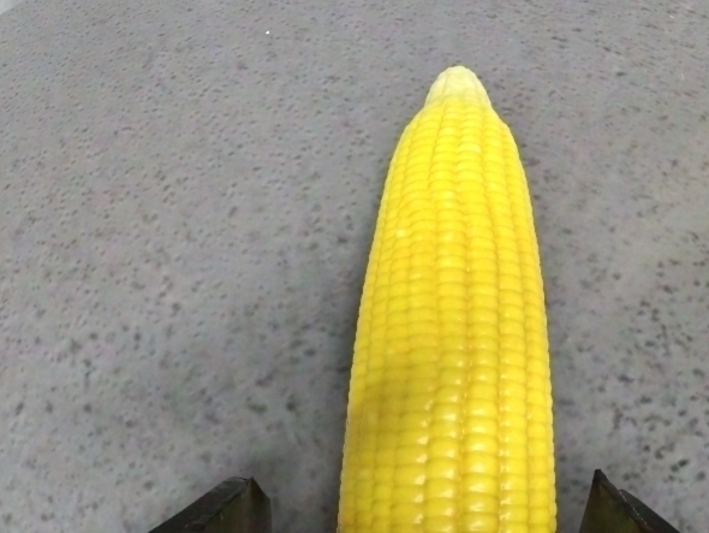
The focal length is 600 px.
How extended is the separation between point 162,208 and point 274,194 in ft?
0.125

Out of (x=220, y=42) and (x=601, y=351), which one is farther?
(x=220, y=42)

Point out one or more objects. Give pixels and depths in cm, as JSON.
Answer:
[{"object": "yellow corn", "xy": [474, 457], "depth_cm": 10.2}]

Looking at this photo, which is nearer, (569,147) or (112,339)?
(112,339)

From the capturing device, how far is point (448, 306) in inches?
4.65

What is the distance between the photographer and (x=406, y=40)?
222mm

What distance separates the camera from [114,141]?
0.210 metres

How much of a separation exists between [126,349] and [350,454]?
0.283 feet

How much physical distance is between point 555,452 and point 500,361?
0.048 meters

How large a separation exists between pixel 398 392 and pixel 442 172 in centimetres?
5.5

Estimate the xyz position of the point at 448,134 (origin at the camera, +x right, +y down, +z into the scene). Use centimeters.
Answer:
(2.3, -3.4, 14.8)

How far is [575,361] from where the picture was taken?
0.155 meters

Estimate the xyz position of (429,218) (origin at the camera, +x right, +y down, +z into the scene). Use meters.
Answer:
(0.017, -0.011, 0.133)

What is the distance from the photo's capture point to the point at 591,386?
15.1 centimetres

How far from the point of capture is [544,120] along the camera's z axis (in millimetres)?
198

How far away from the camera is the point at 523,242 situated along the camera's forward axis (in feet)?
0.436

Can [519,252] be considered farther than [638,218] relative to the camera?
No

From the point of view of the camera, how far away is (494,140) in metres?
0.148
